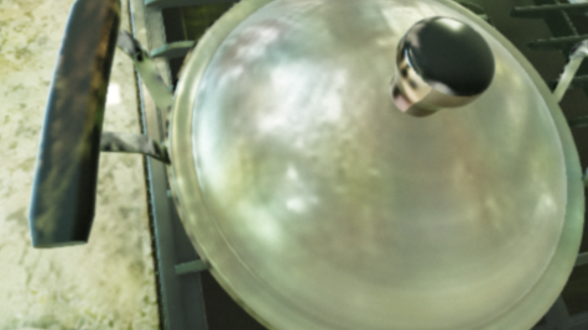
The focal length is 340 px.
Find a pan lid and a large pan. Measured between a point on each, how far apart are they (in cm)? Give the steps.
Pan lid: at (397, 174), depth ~ 17.4 cm
Large pan: at (92, 25), depth ~ 17.9 cm
Offset in the image plane ~ 17.8 cm
Depth offset = 17.9 - 17.4 = 0.5 cm
Straight-line distance = sqrt(offset in the image plane**2 + depth offset**2) = sqrt(17.8**2 + 0.5**2) = 17.8 cm
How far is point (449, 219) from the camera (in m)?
0.172
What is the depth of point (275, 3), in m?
0.234
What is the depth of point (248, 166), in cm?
17.9
